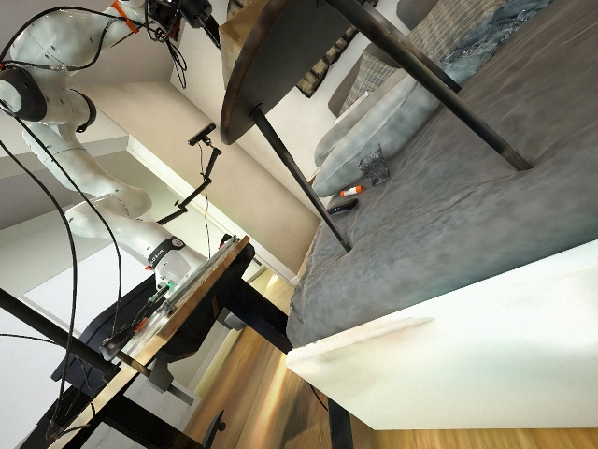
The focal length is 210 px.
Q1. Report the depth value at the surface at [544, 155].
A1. 14.2in

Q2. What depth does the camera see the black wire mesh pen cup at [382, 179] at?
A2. 34.8in

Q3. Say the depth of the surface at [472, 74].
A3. 31.0in

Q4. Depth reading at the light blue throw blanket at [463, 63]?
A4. 32.8in

